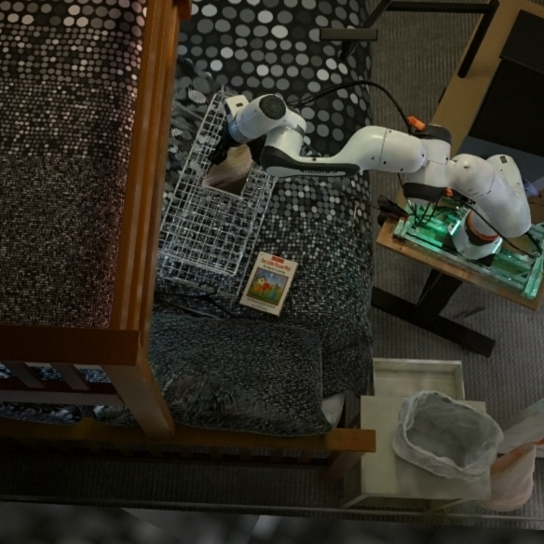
Prompt: Kindly provide the distance between the spot at (242, 110) and the white bin at (436, 438).
Options: 4.03 m | 2.16 m | 1.16 m
Response: 1.16 m

Prompt: Kindly provide the distance between the book at (274, 291) and the white wire shelf rack at (200, 265).
Options: 0.40 m | 0.57 m | 0.81 m
Response: 0.40 m

Prompt: Kindly provide the distance between the spot at (330, 316) and the spot at (338, 510).
Options: 0.22 m | 0.86 m | 0.43 m
Response: 0.86 m

Prompt: Kindly provide the distance between the spot at (450, 46) and the spot at (485, 205).
Options: 3.44 m | 1.87 m
Response: 1.87 m

Prompt: Kindly provide the distance between the spot at (94, 265) and the spot at (47, 150).
Options: 0.15 m | 0.29 m
Response: 0.29 m

Prompt: Depth to the white bin at (436, 438), please.
Options: 3.71 m | 1.02 m | 1.57 m | 2.41 m
Response: 2.41 m

Prompt: depth of the white wire shelf rack at (200, 265)
Options: 3.48 m | 1.37 m | 2.18 m
Response: 2.18 m

